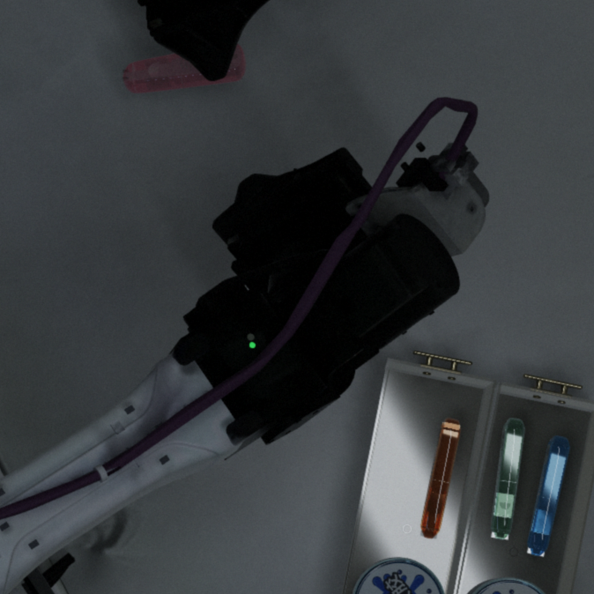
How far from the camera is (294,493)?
5.580ft

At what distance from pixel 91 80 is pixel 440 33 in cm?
26.3

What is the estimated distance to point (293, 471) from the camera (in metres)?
1.70

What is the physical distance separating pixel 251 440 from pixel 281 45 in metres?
0.50

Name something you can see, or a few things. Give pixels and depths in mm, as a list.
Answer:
- translucent green case (512, 441): 1674 mm
- translucent blue case (550, 479): 1673 mm
- translucent orange case (432, 506): 1674 mm

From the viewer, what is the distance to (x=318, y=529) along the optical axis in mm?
1698

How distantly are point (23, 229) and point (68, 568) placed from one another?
0.25 meters

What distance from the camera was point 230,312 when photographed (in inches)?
51.04

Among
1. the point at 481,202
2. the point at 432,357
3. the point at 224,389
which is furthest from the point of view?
the point at 432,357

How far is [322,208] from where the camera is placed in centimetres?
142.5

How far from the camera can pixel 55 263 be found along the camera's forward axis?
1.72 m

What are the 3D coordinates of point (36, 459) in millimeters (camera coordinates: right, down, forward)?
(-140, 87, 1250)

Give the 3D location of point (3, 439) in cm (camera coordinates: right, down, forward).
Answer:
(-21.5, 10.4, 170.5)

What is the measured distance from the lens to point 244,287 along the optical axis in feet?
4.38

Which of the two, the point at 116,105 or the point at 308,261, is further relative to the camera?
the point at 116,105

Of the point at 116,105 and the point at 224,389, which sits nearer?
the point at 224,389

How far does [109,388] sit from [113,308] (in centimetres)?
5.9

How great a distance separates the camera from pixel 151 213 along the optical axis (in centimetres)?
172.5
